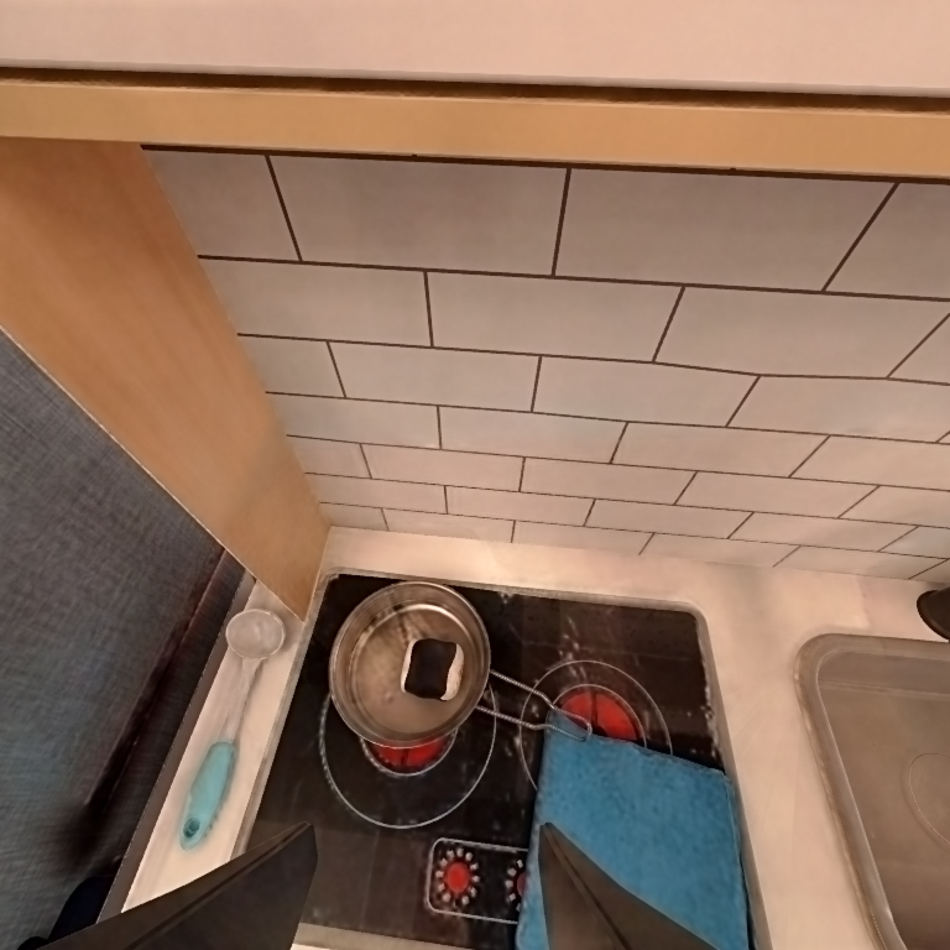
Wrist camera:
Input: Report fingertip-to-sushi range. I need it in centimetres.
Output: 16.9
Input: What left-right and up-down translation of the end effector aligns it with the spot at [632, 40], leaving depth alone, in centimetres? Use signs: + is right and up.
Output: (3.6, 15.3)
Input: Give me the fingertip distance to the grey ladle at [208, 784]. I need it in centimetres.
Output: 23.0
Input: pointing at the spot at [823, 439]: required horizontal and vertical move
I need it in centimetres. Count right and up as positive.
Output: (18.7, 6.1)
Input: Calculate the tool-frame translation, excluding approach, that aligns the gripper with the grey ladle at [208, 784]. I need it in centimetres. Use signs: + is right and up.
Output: (-14.2, -13.4)
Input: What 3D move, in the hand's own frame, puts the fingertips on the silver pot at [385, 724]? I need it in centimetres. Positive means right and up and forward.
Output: (-4.4, -11.6, 14.7)
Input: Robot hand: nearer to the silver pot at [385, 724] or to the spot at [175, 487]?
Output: spot at [175, 487]
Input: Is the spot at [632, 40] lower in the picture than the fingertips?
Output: No.
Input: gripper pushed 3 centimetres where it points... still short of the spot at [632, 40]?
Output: No.
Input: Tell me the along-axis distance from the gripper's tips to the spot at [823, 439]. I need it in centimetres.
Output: 14.9
